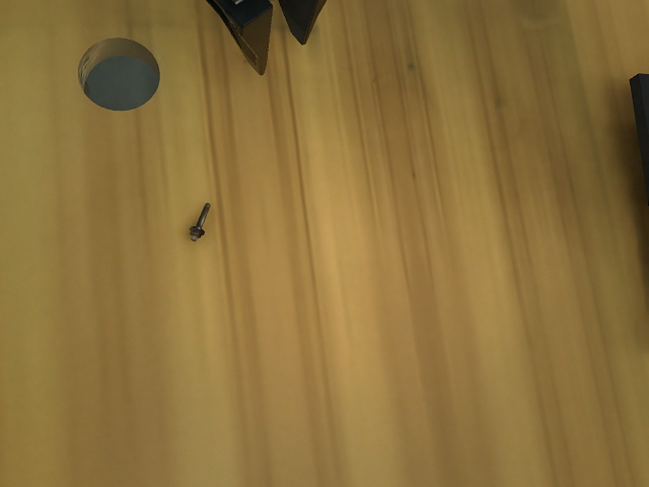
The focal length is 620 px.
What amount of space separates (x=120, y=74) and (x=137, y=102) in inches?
2.54

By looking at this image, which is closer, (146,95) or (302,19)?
(302,19)

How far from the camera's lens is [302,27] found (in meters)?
0.378

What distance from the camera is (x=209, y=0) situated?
34.9 centimetres

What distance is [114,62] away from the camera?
1.177 meters

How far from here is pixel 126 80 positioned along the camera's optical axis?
117.5 centimetres

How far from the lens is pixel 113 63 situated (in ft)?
3.859

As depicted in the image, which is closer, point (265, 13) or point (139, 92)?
point (265, 13)

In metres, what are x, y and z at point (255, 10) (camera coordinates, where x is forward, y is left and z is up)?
(0.307, 0.034, 0.115)

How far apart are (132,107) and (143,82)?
0.177 feet

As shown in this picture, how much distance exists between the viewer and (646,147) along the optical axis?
453mm

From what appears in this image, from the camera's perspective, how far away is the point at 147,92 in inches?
46.39

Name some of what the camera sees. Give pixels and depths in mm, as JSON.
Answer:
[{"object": "short flanged screw", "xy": [199, 225], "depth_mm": 397}]

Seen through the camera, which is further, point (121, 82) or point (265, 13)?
point (121, 82)

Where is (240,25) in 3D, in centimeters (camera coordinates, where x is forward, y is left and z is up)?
(30.5, 4.1, 10.7)

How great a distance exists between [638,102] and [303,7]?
26.6 centimetres

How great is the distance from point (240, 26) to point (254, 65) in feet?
0.239

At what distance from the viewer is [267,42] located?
0.343 meters
